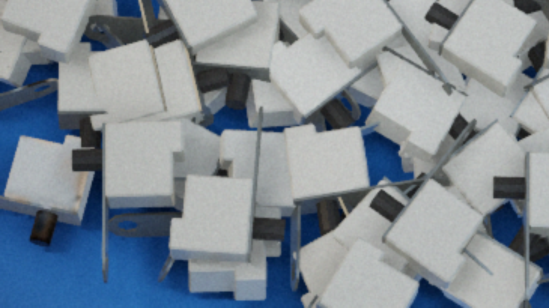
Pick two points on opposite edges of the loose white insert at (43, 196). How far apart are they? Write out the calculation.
Physical size ~ 2.4 cm
Endpoints: (31, 243), (58, 142)
Apparent size = sqrt((58 - 31)**2 + (243 - 142)**2) = 105 px
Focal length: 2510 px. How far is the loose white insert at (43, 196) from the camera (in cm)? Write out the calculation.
Distance = focal length * physical size / apparent size = 2510 * 2.4 / 105 = 57.4 cm
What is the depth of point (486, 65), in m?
0.591
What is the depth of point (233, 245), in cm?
57.4
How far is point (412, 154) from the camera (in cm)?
59.3
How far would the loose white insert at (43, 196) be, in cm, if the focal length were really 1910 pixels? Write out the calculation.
Distance = focal length * physical size / apparent size = 1910 * 2.4 / 105 = 43.7 cm
